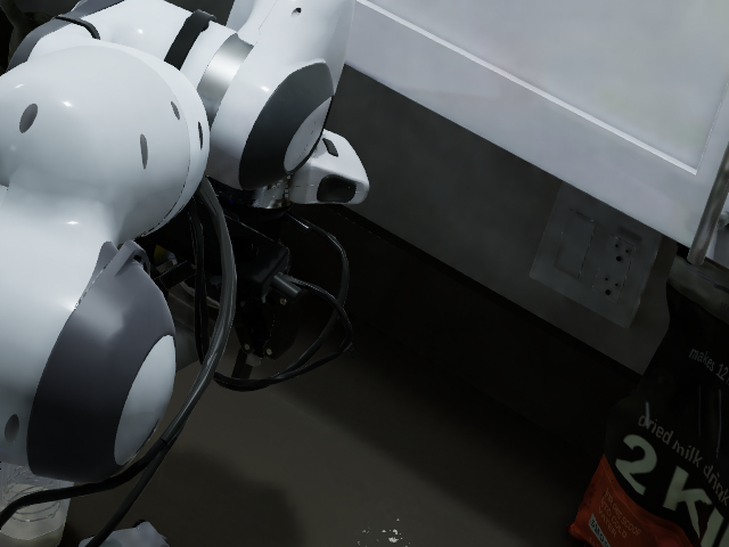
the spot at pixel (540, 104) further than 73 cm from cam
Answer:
Yes
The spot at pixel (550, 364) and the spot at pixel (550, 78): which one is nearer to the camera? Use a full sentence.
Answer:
Between the spot at pixel (550, 364) and the spot at pixel (550, 78), the one closer to the camera is the spot at pixel (550, 78).
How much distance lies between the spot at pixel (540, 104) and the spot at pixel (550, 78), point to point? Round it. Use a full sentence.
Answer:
Measured point to point, the spot at pixel (540, 104) and the spot at pixel (550, 78) are 2 cm apart.
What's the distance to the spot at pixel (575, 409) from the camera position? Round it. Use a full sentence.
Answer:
From the viewpoint of this photo, the spot at pixel (575, 409) is 194 cm away.
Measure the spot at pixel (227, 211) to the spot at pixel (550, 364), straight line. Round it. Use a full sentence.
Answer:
Measured in 3D, the distance from the spot at pixel (227, 211) to the spot at pixel (550, 364) is 63 cm.
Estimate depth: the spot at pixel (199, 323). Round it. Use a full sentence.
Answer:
The spot at pixel (199, 323) is at a depth of 137 cm.
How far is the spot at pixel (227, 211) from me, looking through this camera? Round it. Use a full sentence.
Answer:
In camera coordinates, the spot at pixel (227, 211) has a depth of 139 cm.
